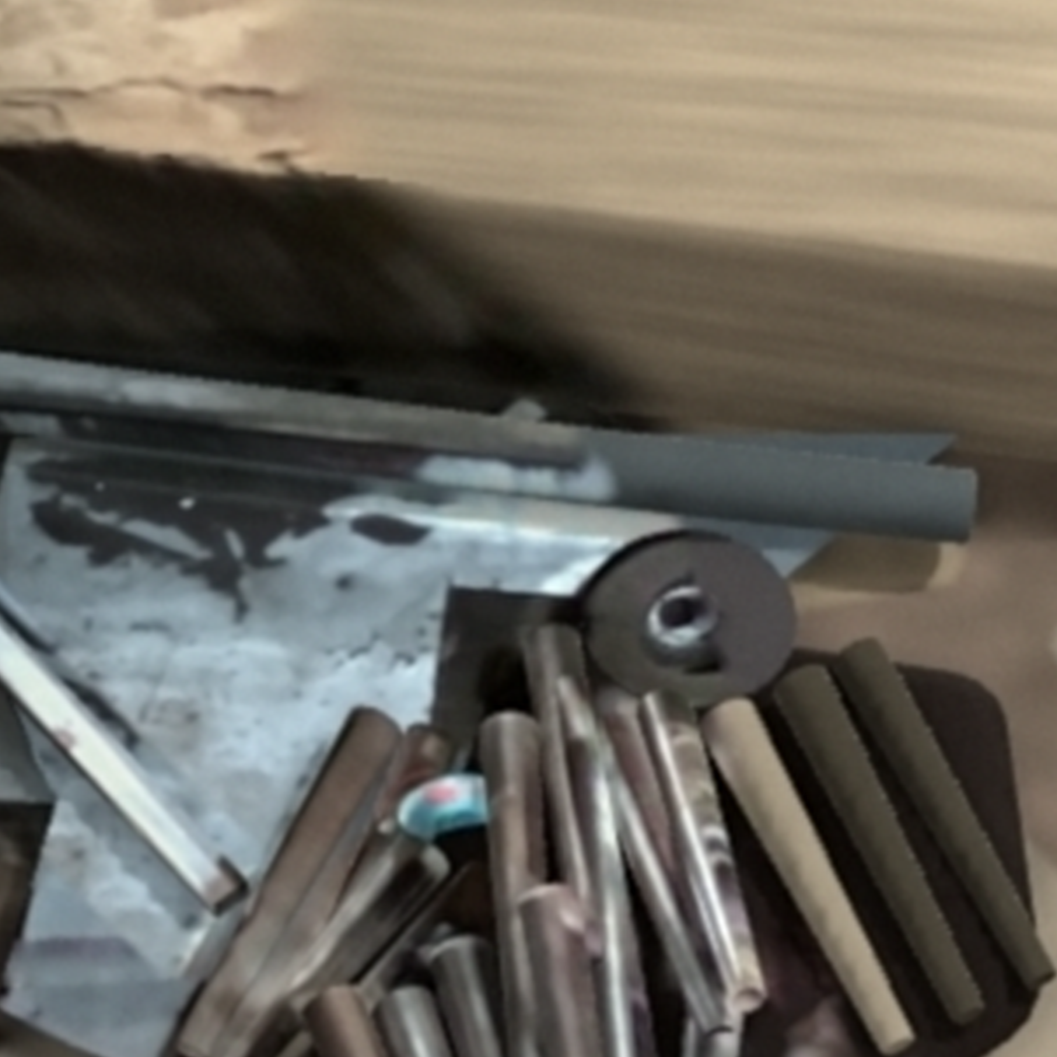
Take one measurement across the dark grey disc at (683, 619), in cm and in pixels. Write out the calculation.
True size ≈ 9.0 cm
Endpoints: (581, 619), (797, 619)
Size in the image = 797 - 581 = 216 px
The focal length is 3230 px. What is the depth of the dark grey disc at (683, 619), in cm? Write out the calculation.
Distance = focal length · true size / size in the image = 3230 · 9.0 / 216 = 134.6 cm
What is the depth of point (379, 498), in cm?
136.6
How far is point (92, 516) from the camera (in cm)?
134.4
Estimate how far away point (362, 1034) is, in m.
1.204
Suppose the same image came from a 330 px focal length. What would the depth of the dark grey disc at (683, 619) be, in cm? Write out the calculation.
Distance = focal length · true size / size in the image = 330 · 9.0 / 216 = 13.8 cm
